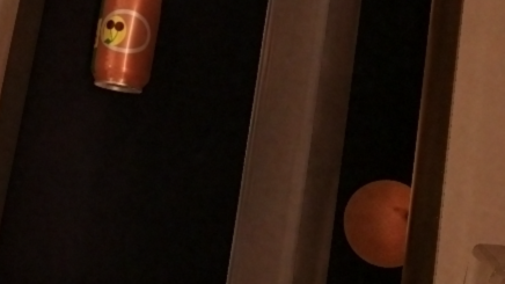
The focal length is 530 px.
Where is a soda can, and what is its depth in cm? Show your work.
Pixel: (123, 37)
Endpoints: (97, 28), (156, 37)
Span in the image = sqrt((156 - 97)**2 + (37 - 28)**2) = 60 px
Real span ~ 6.4 cm
Depth = focal length * real span / span in the image = 530 * 6.4 / 60 = 56.5 cm
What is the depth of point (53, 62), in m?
0.61
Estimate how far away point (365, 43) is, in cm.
40.7
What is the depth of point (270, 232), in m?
0.31
